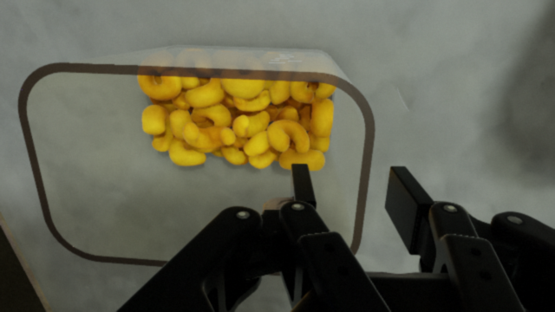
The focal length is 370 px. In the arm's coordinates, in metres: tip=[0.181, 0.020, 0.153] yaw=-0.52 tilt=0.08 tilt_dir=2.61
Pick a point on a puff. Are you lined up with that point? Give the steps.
Puff: at (197, 97)
Where the gripper would land: (332, 110)
Error right in the image ≈ -0.098 m
Error up in the image ≈ 0.015 m
Image right, in the arm's axes = (cos(yaw), sin(yaw)) = (cos(-0.52), sin(-0.52)) = (0.868, -0.497)
Image up, in the arm's axes = (-sin(yaw), cos(yaw)) = (0.497, 0.868)
Move = error right × image right + error up × image up = -0.098 × (0.868, -0.497) + 0.015 × (0.497, 0.868) = (-0.078, 0.062) m
New position = tip + move = (0.181, 0.020) + (-0.078, 0.062) = (0.103, 0.082) m
Length of the move = √((-0.078)² + 0.062²) = 0.100 m
Lined up (within 0.02 m)? 0.100 ≥ 0.02, so no
